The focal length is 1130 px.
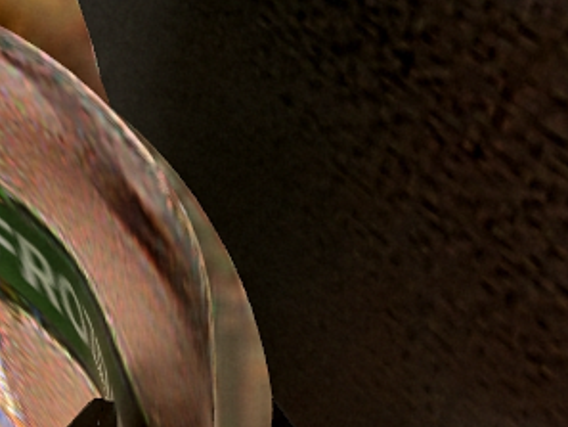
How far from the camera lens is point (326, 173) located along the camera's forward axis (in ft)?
0.789

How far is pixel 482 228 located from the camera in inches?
8.30

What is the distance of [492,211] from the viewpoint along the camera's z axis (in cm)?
20.8

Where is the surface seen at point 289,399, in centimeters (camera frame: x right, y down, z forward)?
(0.1, 4.3, 27.0)

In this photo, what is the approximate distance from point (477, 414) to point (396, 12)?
79 mm

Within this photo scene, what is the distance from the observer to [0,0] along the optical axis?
0.637 ft

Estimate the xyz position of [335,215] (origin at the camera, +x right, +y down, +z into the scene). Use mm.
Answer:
(11, 0, 241)

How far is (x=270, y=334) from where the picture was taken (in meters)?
0.270

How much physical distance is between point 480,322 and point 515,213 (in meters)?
0.025

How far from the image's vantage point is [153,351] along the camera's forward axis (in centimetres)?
13.6

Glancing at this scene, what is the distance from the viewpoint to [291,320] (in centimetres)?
26.2

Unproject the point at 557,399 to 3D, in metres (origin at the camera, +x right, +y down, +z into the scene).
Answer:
(0.049, 0.033, 0.208)

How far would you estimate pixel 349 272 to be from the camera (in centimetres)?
24.3

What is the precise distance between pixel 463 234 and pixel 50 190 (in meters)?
0.083

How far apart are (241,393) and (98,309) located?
0.057 meters

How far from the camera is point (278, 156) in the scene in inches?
9.90

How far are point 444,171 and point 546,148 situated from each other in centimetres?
2.4
